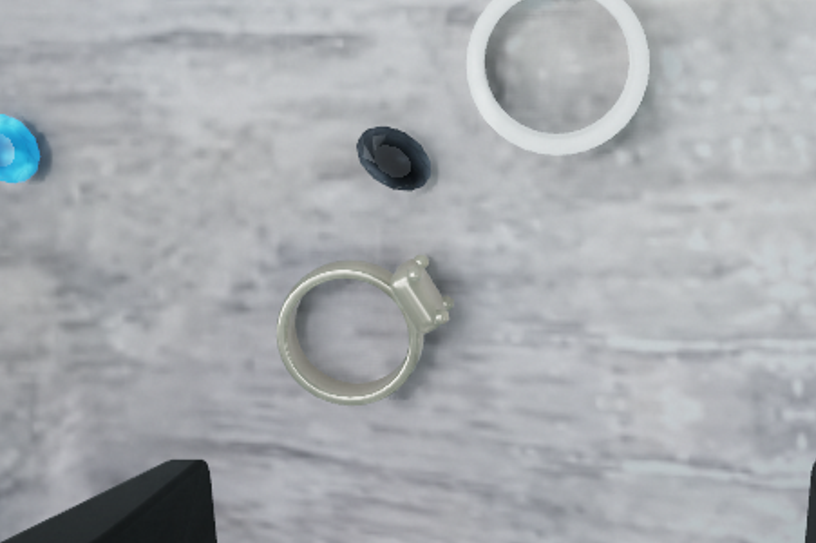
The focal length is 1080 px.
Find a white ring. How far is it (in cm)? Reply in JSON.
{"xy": [594, 136], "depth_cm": 12.5}
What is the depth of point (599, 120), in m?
0.128
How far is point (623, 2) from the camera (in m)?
0.123
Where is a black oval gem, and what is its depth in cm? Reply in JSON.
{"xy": [388, 143], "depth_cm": 12.6}
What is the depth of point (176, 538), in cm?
7.1
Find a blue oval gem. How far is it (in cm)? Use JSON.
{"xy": [0, 142], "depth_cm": 12.6}
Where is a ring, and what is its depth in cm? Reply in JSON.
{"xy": [406, 294], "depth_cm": 12.5}
